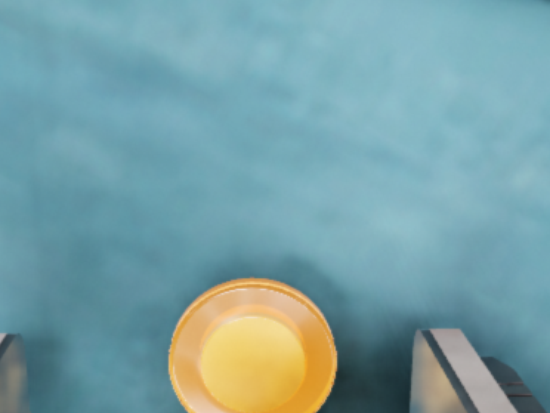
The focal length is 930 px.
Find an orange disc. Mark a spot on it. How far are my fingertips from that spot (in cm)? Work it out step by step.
Where the fingertips would meet: at (221, 387), depth ~ 15.5 cm
Orange disc: at (250, 341), depth ~ 15.9 cm
Ahead = object depth - fingertip depth = 15.9 - 15.5 = 0.4 cm
Right of the fingertips ~ 0.5 cm
Down from the fingertips ~ -0.7 cm
Straight-line distance = sqrt(ahead**2 + right**2 + down**2) = sqrt(0.4**2 + 0.5**2 + (-0.7)**2) = 0.9 cm
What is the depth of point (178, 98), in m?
0.152
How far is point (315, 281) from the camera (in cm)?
16.3
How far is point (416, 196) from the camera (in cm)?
15.9
